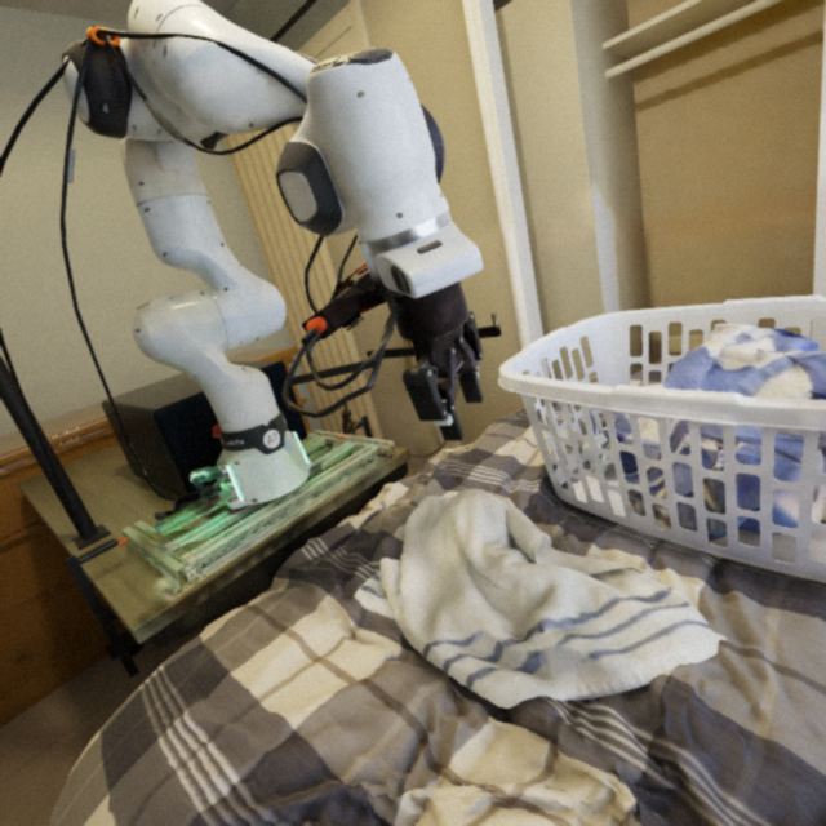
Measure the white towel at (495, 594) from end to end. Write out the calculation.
Real span ~ 35.1 cm
Edges: (404, 542), (648, 682)
Span in pixels = sqrt((648 - 404)**2 + (682 - 542)**2) = 281 px
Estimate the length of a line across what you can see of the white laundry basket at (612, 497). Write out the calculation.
Real span ~ 34.3 cm
Edges: (535, 438), (818, 438)
Span in pixels = 818 - 535 = 283 px
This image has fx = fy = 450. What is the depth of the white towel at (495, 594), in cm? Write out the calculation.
Distance from the camera = focal length * real span / span in pixels = 450 * 35.1 / 281 = 56.2 cm
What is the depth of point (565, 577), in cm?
52.6
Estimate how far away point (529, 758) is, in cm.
40.5
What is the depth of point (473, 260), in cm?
35.7
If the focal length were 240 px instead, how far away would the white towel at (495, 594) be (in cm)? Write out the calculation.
Distance from the camera = focal length * real span / span in pixels = 240 * 35.1 / 281 = 30.0 cm
